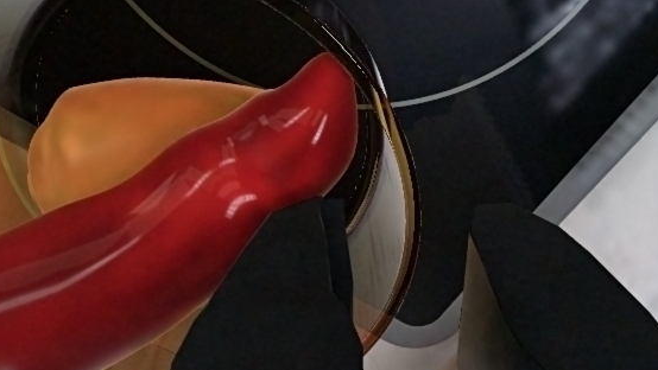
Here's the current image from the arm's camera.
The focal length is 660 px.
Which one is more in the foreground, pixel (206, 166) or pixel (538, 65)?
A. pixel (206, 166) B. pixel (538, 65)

A

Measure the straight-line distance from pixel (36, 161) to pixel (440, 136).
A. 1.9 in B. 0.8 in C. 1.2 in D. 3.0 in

D

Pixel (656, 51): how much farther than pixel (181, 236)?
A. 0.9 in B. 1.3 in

B

